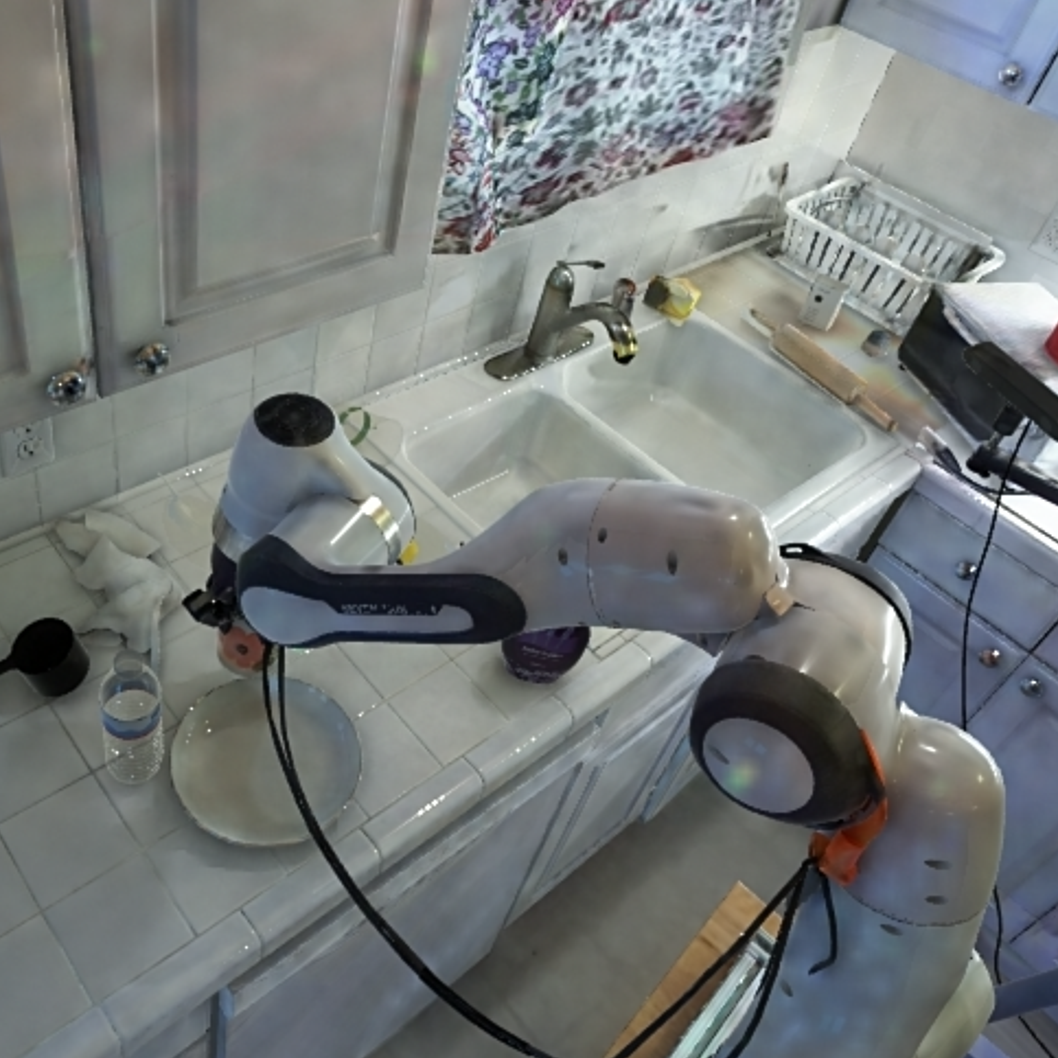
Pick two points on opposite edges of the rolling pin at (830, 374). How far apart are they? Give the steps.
Real span ≈ 36.5 cm
Edges: (742, 309), (898, 425)
Apparent span = √((898 - 742)² + (425 - 309)²) = 194 px
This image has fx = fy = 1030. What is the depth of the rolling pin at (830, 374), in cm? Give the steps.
Depth = focal length × real span / apparent span = 1030 × 36.5 / 194 = 193.8 cm
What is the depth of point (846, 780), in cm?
61.6
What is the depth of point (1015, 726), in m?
1.83
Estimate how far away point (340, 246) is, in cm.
98.0
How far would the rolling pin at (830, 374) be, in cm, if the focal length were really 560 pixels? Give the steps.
Depth = focal length × real span / apparent span = 560 × 36.5 / 194 = 105.4 cm
